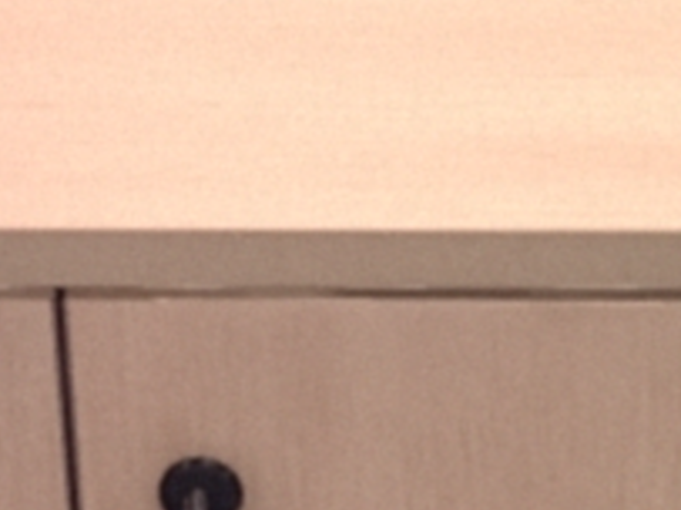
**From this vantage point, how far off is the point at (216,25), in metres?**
Approx. 2.19 m.

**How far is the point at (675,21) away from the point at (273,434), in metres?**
Approx. 0.16 m.

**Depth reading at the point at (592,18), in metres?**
Approx. 2.18 m.

